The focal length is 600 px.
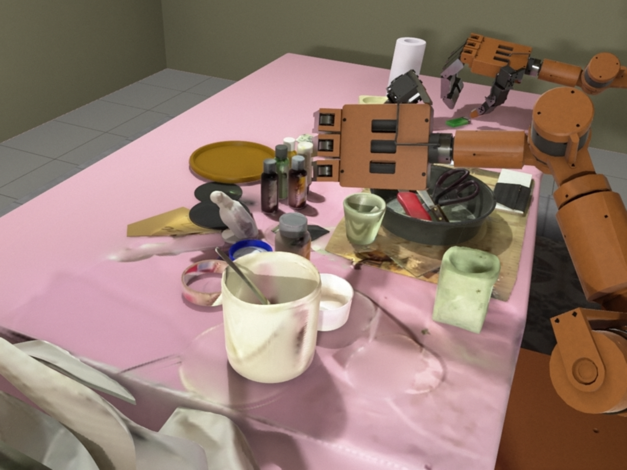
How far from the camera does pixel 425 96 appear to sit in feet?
2.600

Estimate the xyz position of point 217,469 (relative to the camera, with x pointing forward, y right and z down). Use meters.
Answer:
(0.647, -0.104, 0.255)

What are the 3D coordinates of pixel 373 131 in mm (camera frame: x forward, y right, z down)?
(862, 87, -150)

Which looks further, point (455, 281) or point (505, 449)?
point (505, 449)

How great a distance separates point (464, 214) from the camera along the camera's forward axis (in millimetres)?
1162

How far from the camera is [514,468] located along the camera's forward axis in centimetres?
113.4

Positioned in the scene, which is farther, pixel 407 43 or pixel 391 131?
pixel 407 43

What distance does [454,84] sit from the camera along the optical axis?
161.2 cm

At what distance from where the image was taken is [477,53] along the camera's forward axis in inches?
57.88

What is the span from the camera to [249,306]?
27.67 inches

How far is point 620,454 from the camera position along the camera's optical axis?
1173mm

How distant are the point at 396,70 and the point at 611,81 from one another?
48.5 centimetres

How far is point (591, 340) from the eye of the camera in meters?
0.534

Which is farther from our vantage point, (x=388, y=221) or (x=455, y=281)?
(x=388, y=221)

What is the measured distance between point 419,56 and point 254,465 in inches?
41.18

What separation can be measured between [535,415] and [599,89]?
0.755m

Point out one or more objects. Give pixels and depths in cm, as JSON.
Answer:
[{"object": "dark scissors", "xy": [439, 193], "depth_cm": 114.8}, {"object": "small pale green cup", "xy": [357, 203], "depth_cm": 107.0}, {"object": "round brown tray", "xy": [247, 169], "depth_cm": 127.9}, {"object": "light green holder", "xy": [456, 281], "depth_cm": 84.1}]

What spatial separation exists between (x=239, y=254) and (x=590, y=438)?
0.804 m
